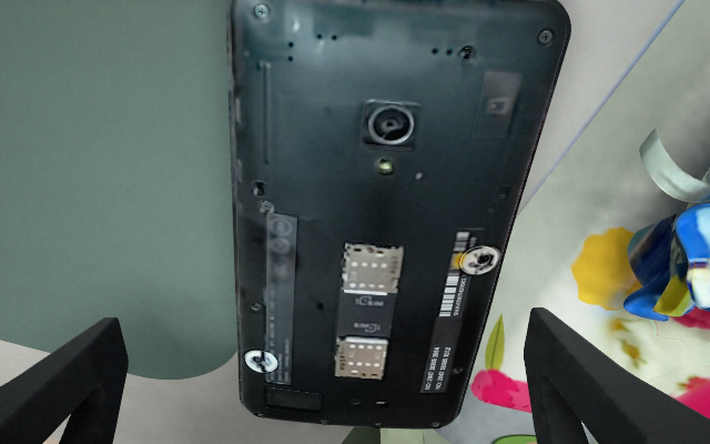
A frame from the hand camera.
Measured at the fingertips, my distance to the blue bolster at pixel <676, 284> is 180 mm.
From the end effector fingertips to the black disassembled smartphone at pixel <432, 113> it is 54 mm.
The side-to-side move that centers the gripper on the spot at <476, 168> is 35 mm right.
The TCP must translate sideways to align with the spot at <123, 229>, by 54 mm left.
In the left-right direction, the spot at <373, 303> is displaced from the claw by 12 mm right.
